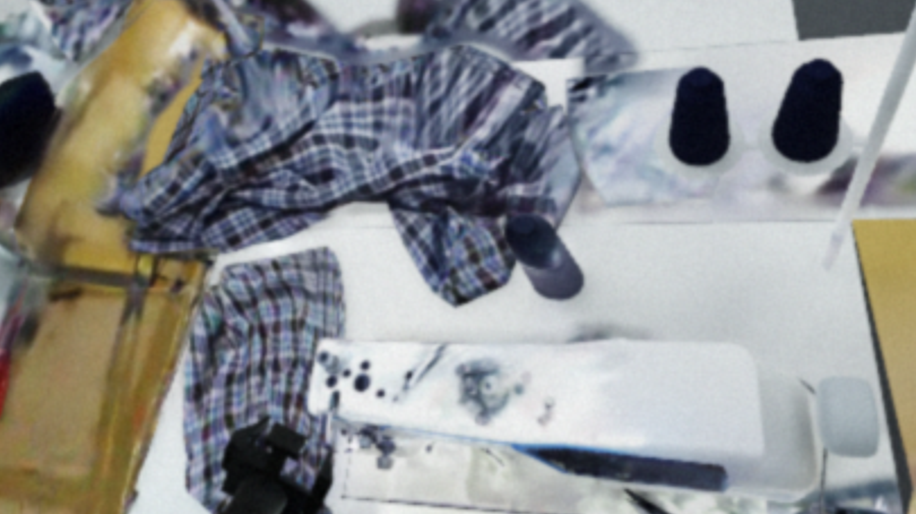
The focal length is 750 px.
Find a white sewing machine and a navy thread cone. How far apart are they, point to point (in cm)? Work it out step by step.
White sewing machine: pixel (688, 440), depth ≈ 74.8 cm
Navy thread cone: pixel (804, 114), depth ≈ 71.9 cm
Offset across the image ≈ 33.9 cm
Depth offset = 74.8 - 71.9 = 2.9 cm
Total distance = √(offset across the image² + depth offset²) = √(33.9² + 2.9²) = 34.0 cm
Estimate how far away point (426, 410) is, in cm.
82.9
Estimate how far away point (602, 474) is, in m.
0.81
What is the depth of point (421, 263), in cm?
119.0
